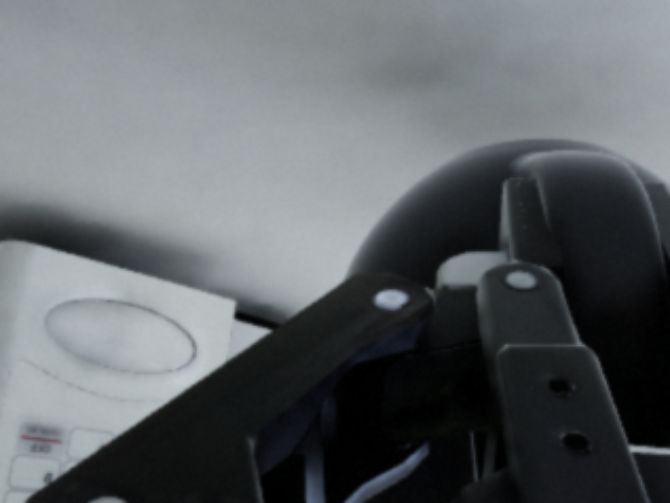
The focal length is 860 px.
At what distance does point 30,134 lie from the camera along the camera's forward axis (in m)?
0.295

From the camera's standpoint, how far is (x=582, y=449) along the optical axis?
0.082 metres

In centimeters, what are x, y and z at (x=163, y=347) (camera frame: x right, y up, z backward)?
(-6.9, -3.9, -36.7)

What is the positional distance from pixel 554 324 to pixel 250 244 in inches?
11.08

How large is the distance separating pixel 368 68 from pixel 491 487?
0.531 ft

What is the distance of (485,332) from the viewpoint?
4.37 inches

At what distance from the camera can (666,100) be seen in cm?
23.4

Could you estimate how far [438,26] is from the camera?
21.2 centimetres

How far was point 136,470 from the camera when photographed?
0.088 m

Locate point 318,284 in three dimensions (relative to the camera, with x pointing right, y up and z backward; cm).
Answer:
(-0.8, -1.6, -43.2)

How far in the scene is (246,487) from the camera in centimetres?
8.5

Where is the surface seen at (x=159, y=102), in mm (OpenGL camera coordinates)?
(-52, 45, -265)

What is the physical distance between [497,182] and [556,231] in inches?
1.97

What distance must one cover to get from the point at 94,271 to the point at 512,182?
9.32 inches

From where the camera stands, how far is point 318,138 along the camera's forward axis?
278 millimetres

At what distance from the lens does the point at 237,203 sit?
0.338 metres

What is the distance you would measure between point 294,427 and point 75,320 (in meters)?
0.264
